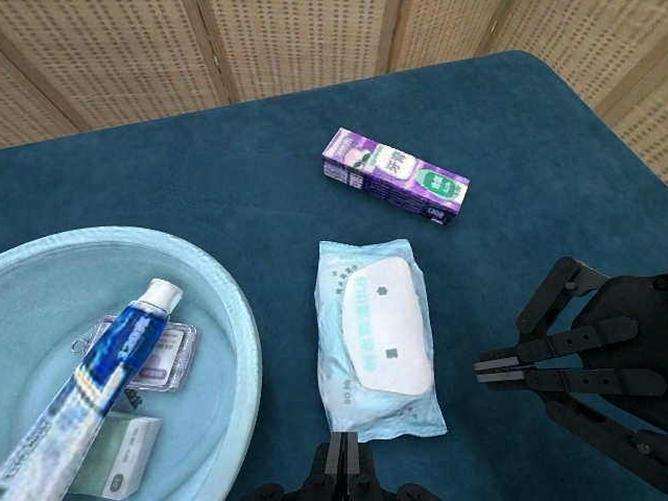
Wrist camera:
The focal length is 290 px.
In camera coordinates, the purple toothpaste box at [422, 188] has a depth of 0.342 meters.
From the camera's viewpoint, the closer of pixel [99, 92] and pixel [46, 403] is pixel [46, 403].
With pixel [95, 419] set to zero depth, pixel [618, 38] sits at 0.419 meters.
